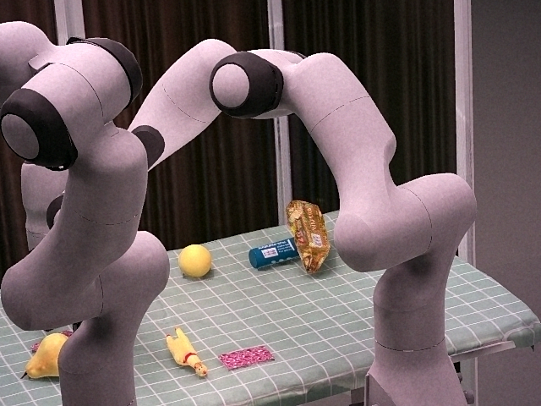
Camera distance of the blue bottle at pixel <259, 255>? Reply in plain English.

3.47 m or so.

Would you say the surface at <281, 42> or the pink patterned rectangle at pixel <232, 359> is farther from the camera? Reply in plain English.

The surface at <281, 42> is more distant.

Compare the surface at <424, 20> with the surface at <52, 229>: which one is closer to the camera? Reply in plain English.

Going with the surface at <52, 229>.

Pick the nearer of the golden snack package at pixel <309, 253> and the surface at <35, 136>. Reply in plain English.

The closer one is the surface at <35, 136>.

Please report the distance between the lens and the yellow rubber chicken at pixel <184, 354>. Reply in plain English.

Depth: 3.13 m.

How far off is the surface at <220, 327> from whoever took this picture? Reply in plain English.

It's about 3.28 m away.

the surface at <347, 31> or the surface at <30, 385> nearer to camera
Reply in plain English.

The surface at <30, 385> is in front.

